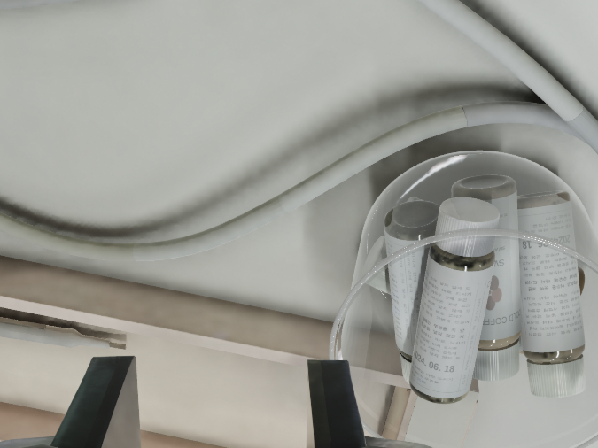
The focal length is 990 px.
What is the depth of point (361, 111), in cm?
38.5
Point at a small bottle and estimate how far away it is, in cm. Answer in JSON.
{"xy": [450, 344], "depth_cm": 36.6}
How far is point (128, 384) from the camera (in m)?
0.162
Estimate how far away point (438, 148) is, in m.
0.391
